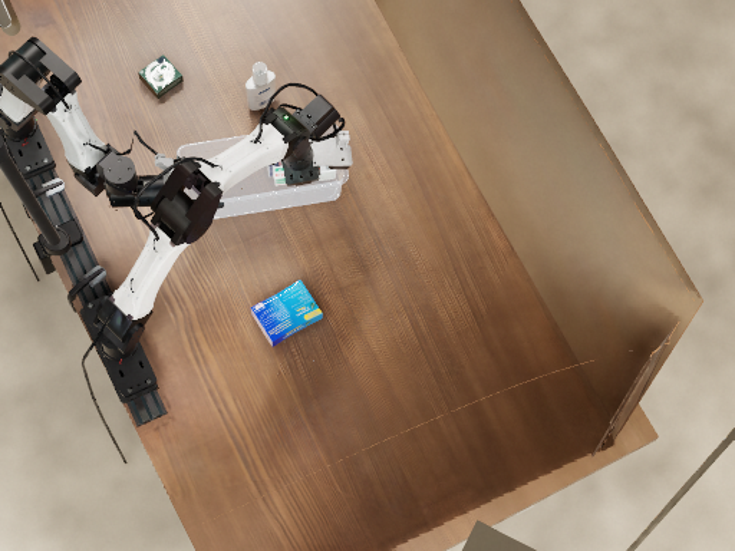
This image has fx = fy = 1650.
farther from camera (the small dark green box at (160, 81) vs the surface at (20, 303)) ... the surface at (20, 303)
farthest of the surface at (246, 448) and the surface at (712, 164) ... the surface at (712, 164)
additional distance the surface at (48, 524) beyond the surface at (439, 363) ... 0.61 meters
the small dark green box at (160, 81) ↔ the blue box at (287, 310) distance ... 0.55 meters
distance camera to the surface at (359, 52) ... 3.37 meters
